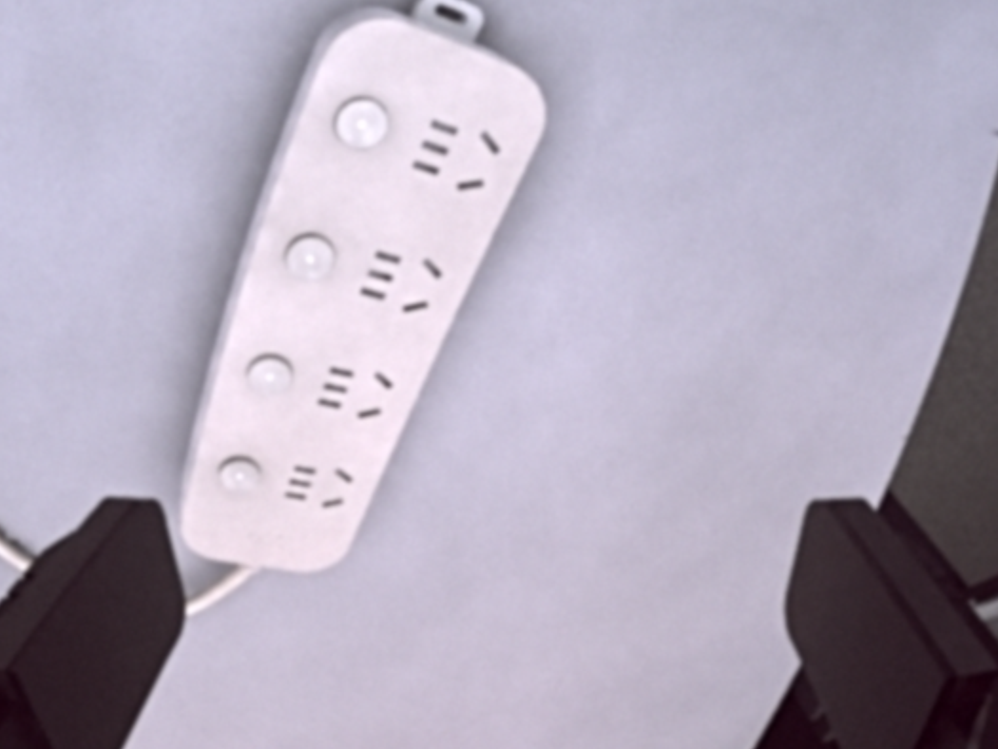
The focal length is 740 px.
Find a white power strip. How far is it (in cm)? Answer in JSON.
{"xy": [369, 206], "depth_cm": 20.2}
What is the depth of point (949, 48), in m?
0.24
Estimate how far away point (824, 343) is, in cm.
32.5
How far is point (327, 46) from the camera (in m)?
0.17
